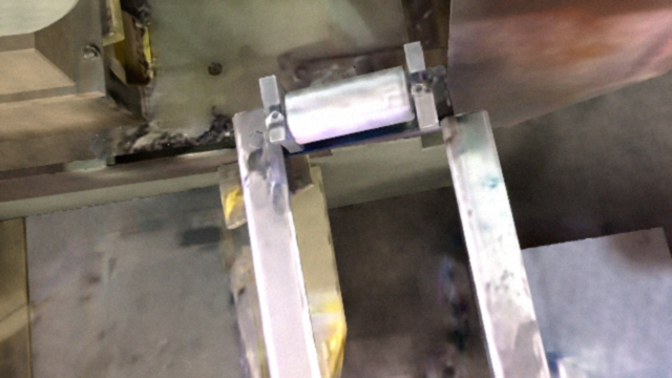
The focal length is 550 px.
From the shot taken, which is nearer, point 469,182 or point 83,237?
point 469,182

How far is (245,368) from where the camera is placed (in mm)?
830

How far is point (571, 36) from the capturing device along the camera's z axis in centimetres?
51.9

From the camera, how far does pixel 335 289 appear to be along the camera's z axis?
0.82 m

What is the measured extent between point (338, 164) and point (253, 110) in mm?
332

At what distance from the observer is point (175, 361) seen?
0.83m

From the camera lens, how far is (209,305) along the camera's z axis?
85.0 cm

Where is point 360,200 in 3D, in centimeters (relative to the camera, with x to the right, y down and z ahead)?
(5.7, 2.5, 126.5)

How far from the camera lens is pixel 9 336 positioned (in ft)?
2.78

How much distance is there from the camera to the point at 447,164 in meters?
1.03

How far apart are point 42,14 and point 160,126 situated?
0.958ft

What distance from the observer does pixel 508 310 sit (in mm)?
499

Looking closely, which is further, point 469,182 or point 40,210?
point 40,210

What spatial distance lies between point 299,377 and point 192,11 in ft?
1.81

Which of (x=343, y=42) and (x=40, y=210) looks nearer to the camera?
(x=343, y=42)

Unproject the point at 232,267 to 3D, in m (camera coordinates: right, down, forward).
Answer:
(-0.161, 0.122, 0.859)

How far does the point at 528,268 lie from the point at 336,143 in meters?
0.48
